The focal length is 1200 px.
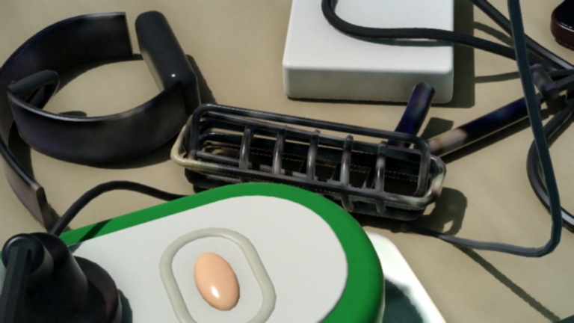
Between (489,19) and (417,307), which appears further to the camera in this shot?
(489,19)

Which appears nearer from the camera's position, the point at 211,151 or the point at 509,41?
the point at 211,151

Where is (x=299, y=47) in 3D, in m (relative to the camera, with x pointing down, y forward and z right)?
(-0.040, 0.421, 0.004)

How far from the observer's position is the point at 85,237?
1.082 feet

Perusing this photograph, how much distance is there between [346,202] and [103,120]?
0.278 ft

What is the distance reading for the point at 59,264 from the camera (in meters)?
0.287

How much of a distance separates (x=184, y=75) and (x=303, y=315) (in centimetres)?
12.8

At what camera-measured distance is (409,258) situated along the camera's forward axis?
0.365 meters

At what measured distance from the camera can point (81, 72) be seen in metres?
0.442

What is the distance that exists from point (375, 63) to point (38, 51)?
0.396ft

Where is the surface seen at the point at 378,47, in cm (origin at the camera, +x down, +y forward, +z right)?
(-4.0, 41.8, 3.2)

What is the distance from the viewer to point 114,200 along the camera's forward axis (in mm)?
390

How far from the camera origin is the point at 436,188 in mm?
367

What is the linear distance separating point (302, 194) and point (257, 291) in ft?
0.129

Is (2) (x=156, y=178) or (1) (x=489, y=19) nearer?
(2) (x=156, y=178)

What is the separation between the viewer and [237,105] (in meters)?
0.423

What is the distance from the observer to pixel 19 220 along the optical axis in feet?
1.265
